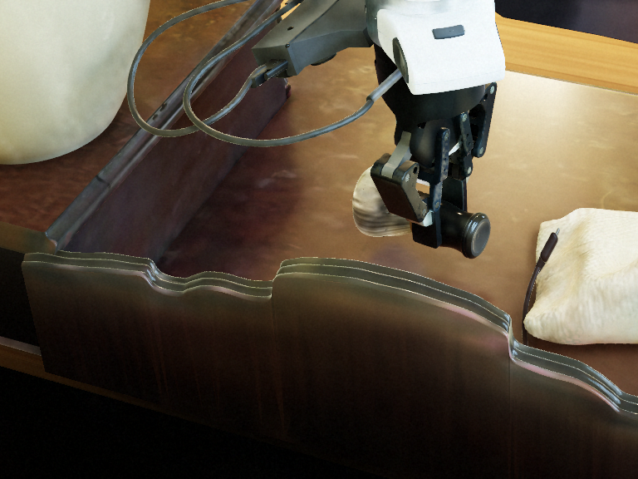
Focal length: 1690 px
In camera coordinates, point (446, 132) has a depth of 120.3 cm.
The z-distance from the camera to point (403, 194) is 118.8 cm.
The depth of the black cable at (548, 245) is 124.8 cm.
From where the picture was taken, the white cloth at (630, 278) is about 116.3 cm away.
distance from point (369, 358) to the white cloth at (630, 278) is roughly 20.3 cm
